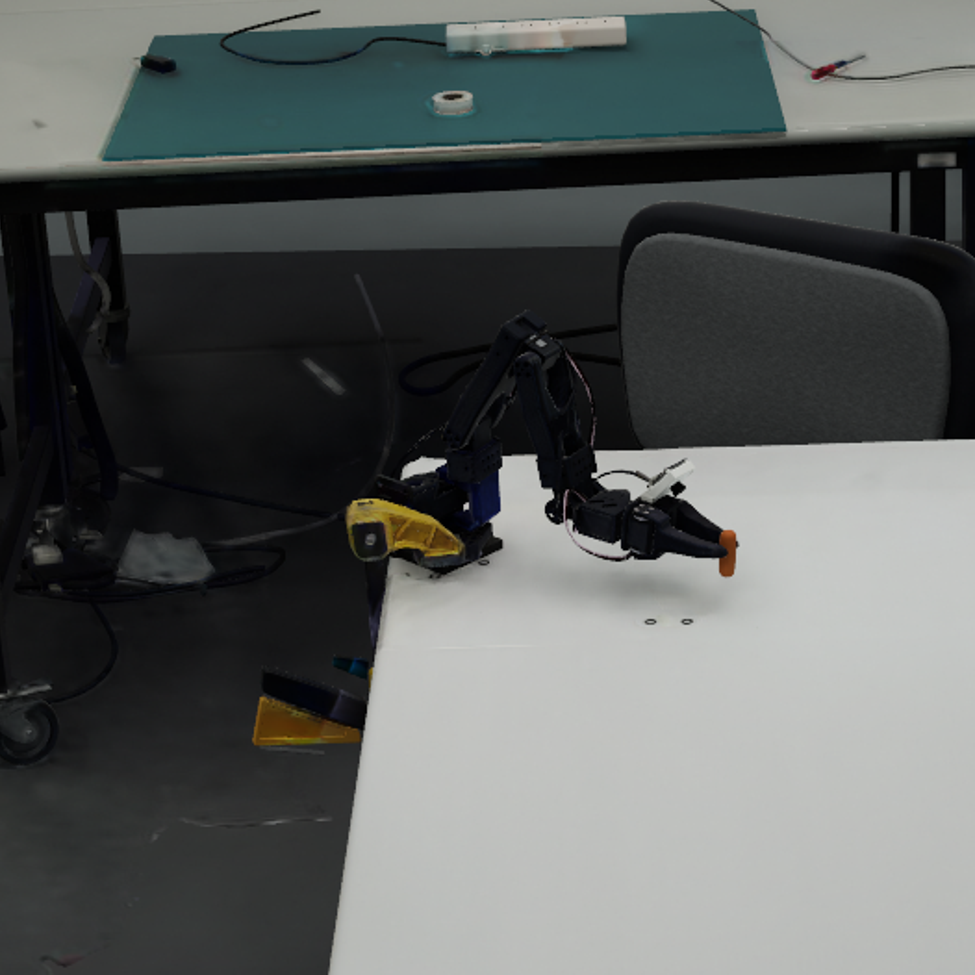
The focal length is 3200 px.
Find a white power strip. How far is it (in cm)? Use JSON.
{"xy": [468, 37], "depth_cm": 461.1}
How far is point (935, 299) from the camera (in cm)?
380.8
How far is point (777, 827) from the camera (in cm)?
253.9
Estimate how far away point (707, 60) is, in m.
4.550
